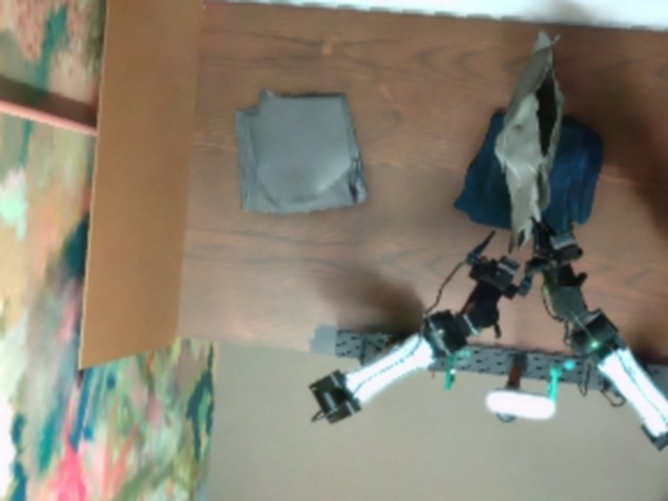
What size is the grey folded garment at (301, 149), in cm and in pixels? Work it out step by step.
Actual size ~ 28.1 cm
Endpoints: (238, 154), (358, 145)
Apparent size = sqrt((358 - 238)**2 + (154 - 145)**2) = 120 px
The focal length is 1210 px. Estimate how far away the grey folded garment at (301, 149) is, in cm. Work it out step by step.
Depth = focal length * actual size / apparent size = 1210 * 28.1 / 120 = 283.3 cm
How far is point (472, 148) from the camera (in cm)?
273.5
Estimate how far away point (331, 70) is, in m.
2.78
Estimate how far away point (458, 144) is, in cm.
273.9
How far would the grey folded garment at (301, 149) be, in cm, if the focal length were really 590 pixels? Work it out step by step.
Depth = focal length * actual size / apparent size = 590 * 28.1 / 120 = 138.2 cm
